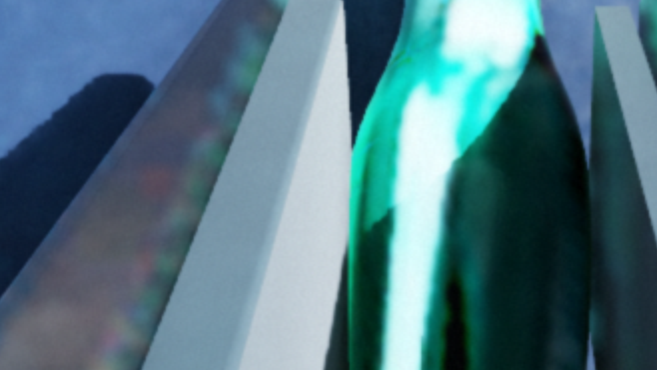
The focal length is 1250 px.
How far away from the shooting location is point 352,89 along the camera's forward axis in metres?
0.091

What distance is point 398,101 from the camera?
7.4cm

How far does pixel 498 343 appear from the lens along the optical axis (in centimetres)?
7.1

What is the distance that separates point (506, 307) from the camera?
2.81 inches

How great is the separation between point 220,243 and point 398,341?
0.089 ft

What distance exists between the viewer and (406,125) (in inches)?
2.89

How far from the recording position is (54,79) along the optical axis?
0.306 ft

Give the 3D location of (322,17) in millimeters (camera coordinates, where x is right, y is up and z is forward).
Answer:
(0, 9, 70)

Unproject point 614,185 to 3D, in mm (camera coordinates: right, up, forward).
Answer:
(15, 0, 63)

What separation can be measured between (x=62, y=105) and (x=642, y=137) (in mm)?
50

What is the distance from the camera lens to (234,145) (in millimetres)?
56

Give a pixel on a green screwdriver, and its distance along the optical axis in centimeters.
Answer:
[452, 135], 7.2 centimeters

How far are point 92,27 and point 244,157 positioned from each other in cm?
4.1

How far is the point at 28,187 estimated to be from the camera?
0.307ft
